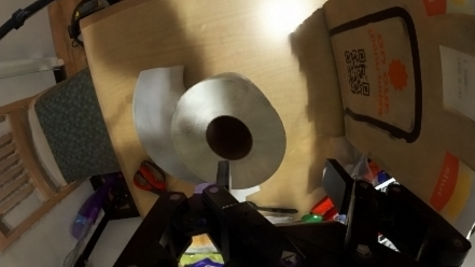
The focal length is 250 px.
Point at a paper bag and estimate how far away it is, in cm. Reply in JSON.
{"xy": [451, 90], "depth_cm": 16.9}
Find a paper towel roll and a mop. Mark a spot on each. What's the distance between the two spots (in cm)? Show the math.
Paper towel roll: pixel (255, 156), depth: about 23.8 cm
Mop: pixel (87, 215), depth: about 114.7 cm
Gap across the image: about 80.9 cm
Depth gap = 114.7 - 23.8 = 90.9 cm
Distance = sqrt(gap across the image^2 + depth gap^2) = sqrt(80.9^2 + 90.9^2) = 121.7 cm
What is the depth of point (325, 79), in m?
0.46
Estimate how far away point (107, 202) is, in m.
1.44
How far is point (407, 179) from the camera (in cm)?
26.9
